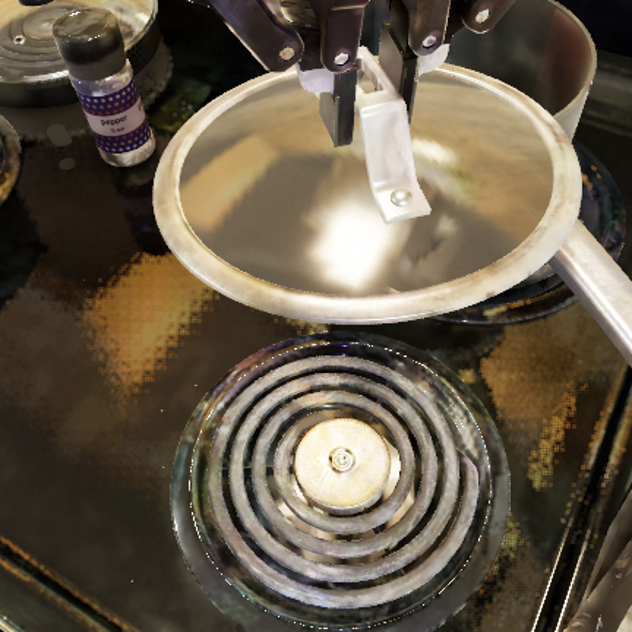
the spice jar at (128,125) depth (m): 0.48
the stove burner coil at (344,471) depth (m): 0.34
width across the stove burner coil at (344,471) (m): 0.14
